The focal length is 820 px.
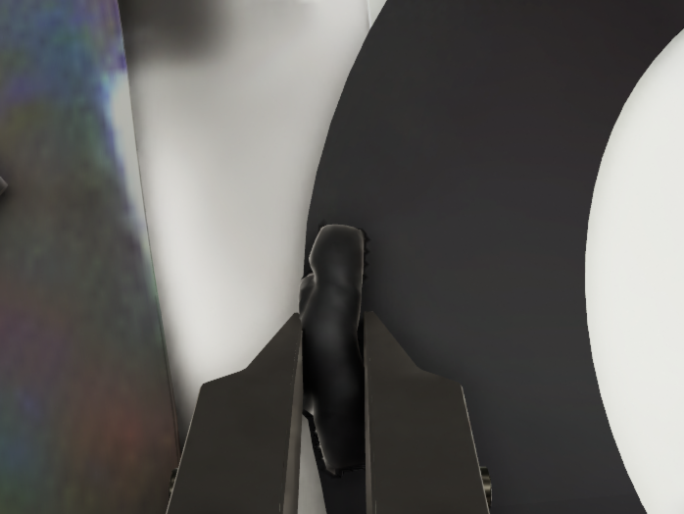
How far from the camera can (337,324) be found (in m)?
0.132

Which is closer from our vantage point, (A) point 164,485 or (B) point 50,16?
(A) point 164,485

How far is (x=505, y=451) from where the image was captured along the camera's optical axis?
0.456 feet

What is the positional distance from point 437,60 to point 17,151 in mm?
82

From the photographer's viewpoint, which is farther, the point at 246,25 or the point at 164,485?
the point at 246,25

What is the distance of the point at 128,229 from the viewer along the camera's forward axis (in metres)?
0.152

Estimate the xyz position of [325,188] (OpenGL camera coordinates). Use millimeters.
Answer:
(-3, 13, -153)

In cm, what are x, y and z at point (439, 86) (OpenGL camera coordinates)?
(1.9, 3.3, -15.8)

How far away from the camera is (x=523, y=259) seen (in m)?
0.148

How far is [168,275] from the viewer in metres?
0.153

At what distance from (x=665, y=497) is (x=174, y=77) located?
4.73 inches

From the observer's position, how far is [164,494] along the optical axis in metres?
0.139

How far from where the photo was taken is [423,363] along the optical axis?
0.143 meters

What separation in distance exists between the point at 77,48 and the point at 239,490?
0.348 feet

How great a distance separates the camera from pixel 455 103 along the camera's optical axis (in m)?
0.157

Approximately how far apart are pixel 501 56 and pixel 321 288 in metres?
0.061

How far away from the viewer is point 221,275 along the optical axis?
0.153 metres

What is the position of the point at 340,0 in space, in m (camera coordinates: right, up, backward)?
(0.000, 0.053, -0.169)

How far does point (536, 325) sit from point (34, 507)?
9.2 centimetres

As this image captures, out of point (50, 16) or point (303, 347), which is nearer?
point (303, 347)

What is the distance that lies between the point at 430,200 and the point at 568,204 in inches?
1.00
